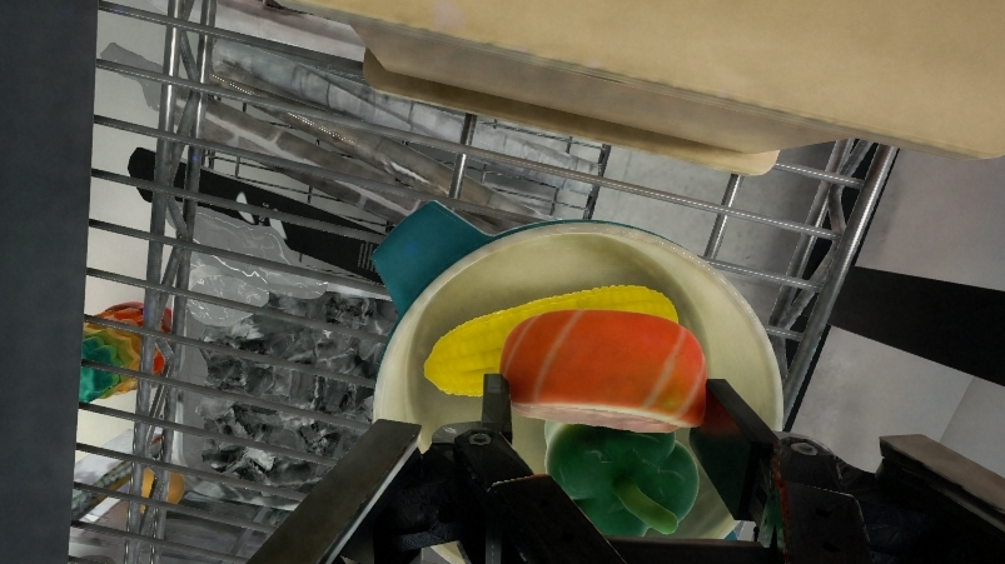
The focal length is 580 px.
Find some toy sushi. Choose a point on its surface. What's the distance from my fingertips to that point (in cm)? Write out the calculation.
Where the fingertips would meet: at (597, 402), depth ≈ 17.2 cm
Toy sushi: at (627, 360), depth ≈ 14.8 cm
Ahead = object depth − fingertip depth = 14.8 − 17.2 = -2.4 cm
Right of the fingertips ≈ 0.2 cm
Down from the fingertips ≈ -1.2 cm
Total distance = √(ahead² + right² + down²) = √((-2.4)² + 0.2² + (-1.2)²) = 2.7 cm
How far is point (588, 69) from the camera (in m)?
0.110
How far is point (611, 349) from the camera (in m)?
0.149
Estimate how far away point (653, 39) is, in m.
0.107
